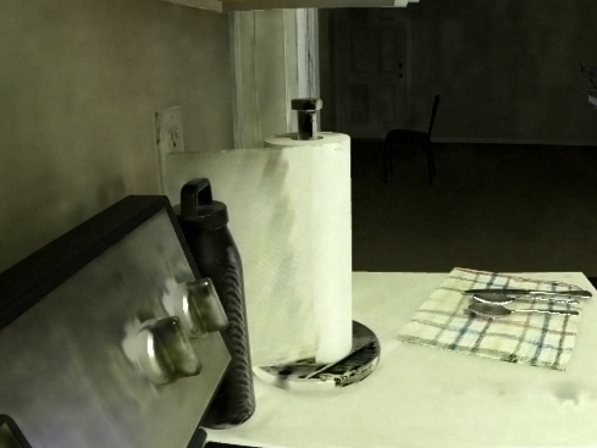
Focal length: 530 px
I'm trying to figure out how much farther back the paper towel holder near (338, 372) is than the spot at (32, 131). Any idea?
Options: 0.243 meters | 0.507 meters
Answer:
0.243 meters
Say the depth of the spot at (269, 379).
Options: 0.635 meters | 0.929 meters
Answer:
0.635 meters
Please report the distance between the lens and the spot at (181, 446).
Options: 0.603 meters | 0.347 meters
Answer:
0.347 meters
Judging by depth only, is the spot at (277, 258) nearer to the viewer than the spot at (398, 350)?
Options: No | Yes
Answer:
Yes
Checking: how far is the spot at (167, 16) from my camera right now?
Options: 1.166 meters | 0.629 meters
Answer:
0.629 meters
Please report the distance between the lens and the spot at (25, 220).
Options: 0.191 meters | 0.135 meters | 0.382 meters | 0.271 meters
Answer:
0.382 meters
